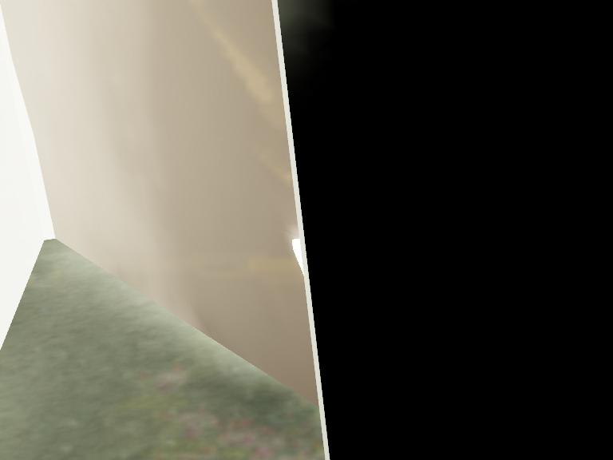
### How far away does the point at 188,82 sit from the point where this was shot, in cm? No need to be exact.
Approximately 318cm.

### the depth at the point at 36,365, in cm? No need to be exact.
Estimated at 364cm.

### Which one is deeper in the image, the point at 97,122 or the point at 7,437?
The more distant is the point at 97,122.

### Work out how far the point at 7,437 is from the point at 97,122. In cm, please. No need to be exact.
About 154cm.

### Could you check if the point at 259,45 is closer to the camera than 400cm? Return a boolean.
true

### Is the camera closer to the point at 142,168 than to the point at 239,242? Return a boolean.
false

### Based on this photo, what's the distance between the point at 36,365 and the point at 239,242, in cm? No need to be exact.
approx 106cm

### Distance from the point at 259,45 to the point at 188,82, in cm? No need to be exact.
Estimated: 54cm.

